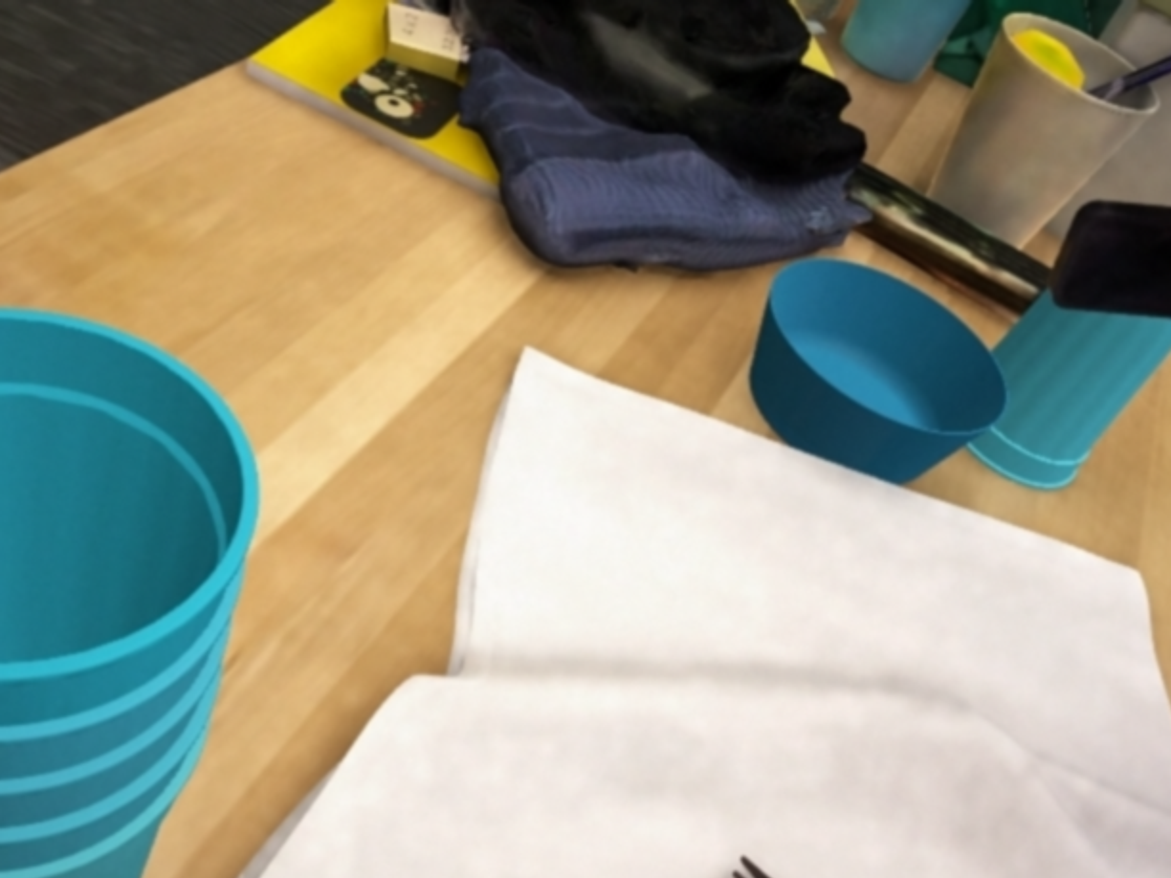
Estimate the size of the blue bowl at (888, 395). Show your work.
Physical size ≈ 11.6 cm
Edges: (759, 332), (1000, 417)
Apparent size = √((1000 − 759)² + (417 − 332)²) = 256 px
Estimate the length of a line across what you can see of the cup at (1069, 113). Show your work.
Physical size ≈ 9.5 cm
Edges: (995, 39), (1111, 156)
Apparent size = √((1111 − 995)² + (156 − 39)²) = 165 px
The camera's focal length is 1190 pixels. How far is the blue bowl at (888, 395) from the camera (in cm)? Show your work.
Distance from the camera = focal length × physical size ÷ apparent size = 1190 × 11.6 ÷ 256 = 53.9 cm
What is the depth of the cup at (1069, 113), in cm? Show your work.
Distance from the camera = focal length × physical size ÷ apparent size = 1190 × 9.5 ÷ 165 = 68.5 cm
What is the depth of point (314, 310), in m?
0.506
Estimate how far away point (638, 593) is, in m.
0.453
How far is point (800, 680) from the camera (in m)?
0.432
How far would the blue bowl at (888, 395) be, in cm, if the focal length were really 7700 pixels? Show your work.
Distance from the camera = focal length × physical size ÷ apparent size = 7700 × 11.6 ÷ 256 = 348.9 cm
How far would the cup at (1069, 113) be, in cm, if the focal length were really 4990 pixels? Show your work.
Distance from the camera = focal length × physical size ÷ apparent size = 4990 × 9.5 ÷ 165 = 287.3 cm
